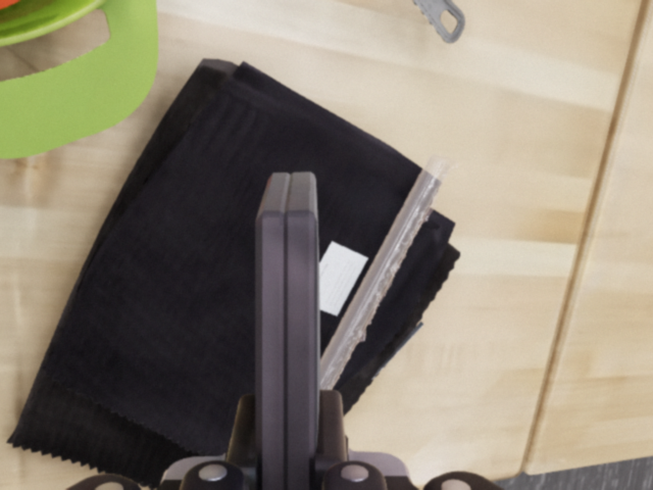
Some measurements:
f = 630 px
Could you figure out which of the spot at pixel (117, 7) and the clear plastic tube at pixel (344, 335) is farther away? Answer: the clear plastic tube at pixel (344, 335)
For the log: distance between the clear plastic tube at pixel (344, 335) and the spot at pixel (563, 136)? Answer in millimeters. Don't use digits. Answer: two hundred thirty-eight millimetres
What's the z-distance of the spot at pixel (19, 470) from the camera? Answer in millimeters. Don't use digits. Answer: three hundred forty-five millimetres
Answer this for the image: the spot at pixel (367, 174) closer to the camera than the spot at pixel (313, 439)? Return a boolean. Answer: false
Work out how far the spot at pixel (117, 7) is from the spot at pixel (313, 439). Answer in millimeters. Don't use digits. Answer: one hundred seventy-nine millimetres
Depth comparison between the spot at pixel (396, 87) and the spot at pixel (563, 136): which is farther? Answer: the spot at pixel (563, 136)
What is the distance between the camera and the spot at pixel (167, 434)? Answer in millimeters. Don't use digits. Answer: three hundred fifty-two millimetres
